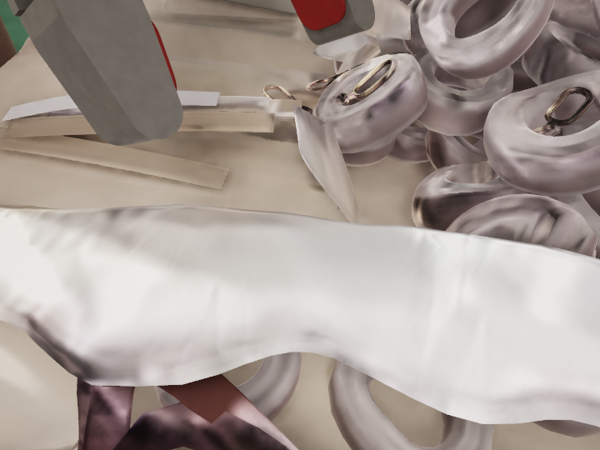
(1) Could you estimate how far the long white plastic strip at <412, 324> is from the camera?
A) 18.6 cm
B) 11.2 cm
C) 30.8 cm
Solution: A
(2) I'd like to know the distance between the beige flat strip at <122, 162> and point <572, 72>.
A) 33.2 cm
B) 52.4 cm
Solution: A
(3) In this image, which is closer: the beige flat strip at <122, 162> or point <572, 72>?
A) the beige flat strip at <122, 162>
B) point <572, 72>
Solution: B
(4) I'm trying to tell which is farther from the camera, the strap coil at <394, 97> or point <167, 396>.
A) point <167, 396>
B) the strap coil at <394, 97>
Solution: B
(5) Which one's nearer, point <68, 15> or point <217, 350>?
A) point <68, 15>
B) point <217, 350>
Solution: A
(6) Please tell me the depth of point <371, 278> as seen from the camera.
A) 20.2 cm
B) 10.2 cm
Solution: A
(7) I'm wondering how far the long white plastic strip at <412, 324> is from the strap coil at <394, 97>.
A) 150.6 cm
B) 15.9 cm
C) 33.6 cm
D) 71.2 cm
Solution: B
